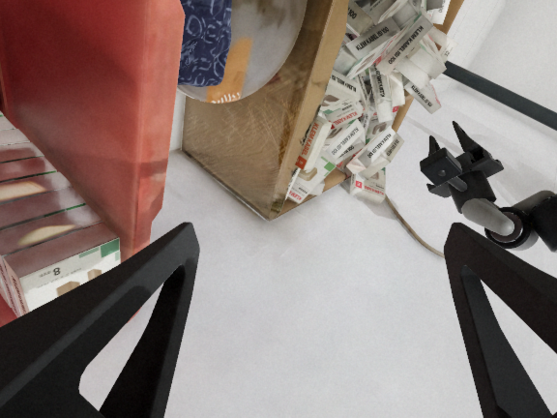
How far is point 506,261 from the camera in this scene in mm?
81

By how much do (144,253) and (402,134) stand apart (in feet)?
3.321

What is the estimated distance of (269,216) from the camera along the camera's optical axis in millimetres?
504

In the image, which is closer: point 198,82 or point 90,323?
point 90,323

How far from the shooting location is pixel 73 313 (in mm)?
71

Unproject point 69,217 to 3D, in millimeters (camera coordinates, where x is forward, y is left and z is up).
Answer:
(284, 163, -6)

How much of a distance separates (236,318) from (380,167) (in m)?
0.386

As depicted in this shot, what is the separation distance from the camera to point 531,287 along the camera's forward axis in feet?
0.230

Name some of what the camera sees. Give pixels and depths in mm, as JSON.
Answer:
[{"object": "small white box", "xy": [404, 68], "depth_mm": 517}]

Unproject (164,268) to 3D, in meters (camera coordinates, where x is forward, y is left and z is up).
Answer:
(0.100, 0.032, -0.017)

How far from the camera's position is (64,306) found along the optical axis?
2.89 inches

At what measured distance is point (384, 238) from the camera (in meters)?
0.568

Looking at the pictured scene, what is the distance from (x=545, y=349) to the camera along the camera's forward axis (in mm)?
468

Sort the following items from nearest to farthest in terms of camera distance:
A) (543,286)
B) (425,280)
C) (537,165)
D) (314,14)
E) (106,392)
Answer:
(543,286) < (106,392) < (314,14) < (425,280) < (537,165)

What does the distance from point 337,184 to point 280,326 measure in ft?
1.081

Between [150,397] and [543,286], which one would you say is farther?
[150,397]

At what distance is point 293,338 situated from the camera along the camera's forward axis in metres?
0.381

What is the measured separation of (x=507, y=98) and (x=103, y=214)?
0.863m
